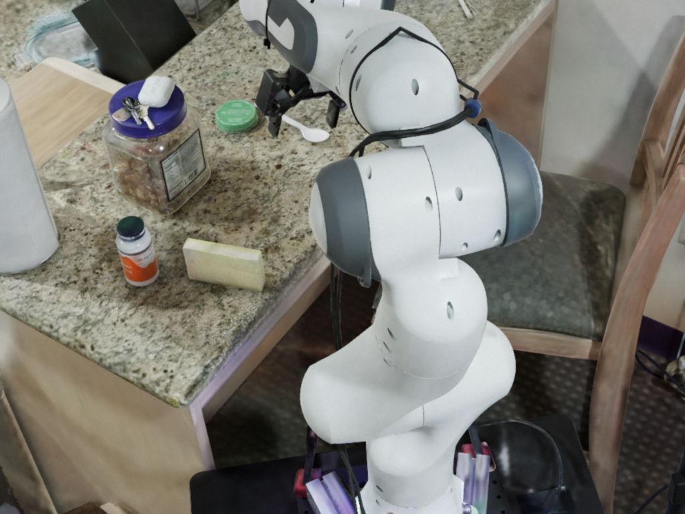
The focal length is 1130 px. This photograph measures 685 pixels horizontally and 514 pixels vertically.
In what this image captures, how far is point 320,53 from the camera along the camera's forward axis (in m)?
1.159

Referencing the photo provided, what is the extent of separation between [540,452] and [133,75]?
102.8 centimetres

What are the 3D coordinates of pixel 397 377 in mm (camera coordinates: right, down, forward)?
(56, 122, 1154)

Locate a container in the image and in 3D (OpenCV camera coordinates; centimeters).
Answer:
(166, 175), at (-26.7, -12.4, 171.6)

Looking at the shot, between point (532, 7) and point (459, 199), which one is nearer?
point (459, 199)

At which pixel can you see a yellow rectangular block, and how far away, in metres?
(245, 263), 1.622 metres

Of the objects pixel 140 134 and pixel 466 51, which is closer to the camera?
pixel 140 134

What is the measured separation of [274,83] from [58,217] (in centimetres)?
49.0

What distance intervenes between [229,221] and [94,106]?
0.509 metres

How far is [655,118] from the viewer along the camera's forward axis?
2.166 meters

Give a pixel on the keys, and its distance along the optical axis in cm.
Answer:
[132,104], 167.7 cm

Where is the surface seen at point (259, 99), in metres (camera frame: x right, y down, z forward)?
(-0.112, -0.212, 1.531)

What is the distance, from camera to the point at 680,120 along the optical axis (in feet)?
6.691

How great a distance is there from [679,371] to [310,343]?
0.885 metres

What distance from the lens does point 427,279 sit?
3.455 feet

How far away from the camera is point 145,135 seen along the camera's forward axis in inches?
65.84

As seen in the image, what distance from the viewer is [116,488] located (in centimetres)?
201.9

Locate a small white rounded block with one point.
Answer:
(162, 86)

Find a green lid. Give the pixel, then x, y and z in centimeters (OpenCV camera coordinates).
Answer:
(230,114), at (-18.9, -24.0, 191.6)

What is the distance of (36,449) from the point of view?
213.5cm

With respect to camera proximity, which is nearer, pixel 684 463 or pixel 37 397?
pixel 684 463

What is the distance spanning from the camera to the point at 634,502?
2.491 m
